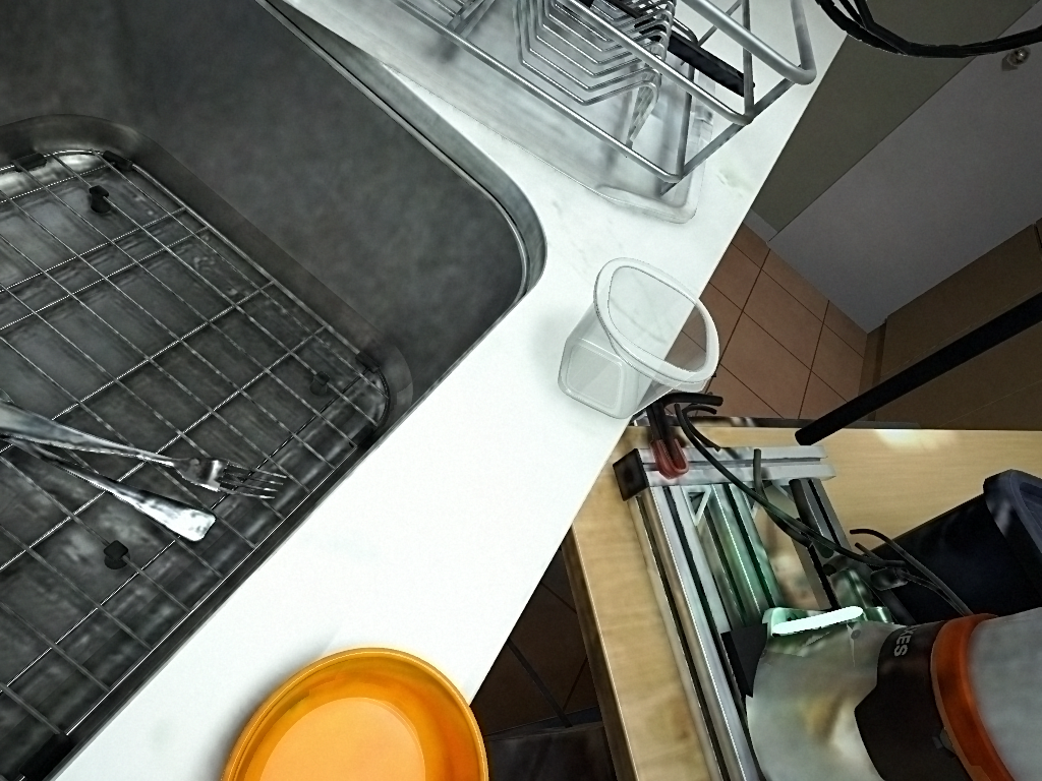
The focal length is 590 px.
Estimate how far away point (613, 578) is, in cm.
50.9
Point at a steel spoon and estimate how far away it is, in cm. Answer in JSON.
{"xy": [173, 520], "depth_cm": 38.8}
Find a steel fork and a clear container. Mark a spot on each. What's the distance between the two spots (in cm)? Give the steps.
Steel fork: at (23, 418), depth ≈ 37.0 cm
Clear container: at (610, 371), depth ≈ 28.3 cm
Offset across the image ≈ 35.6 cm
Depth offset = 37.0 - 28.3 = 8.7 cm
Total distance = sqrt(offset across the image^2 + depth offset^2) = sqrt(35.6^2 + 8.7^2) = 36.6 cm
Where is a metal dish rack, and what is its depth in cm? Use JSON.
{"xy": [721, 23], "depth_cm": 33.4}
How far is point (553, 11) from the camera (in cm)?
53.6
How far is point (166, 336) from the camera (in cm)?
47.1
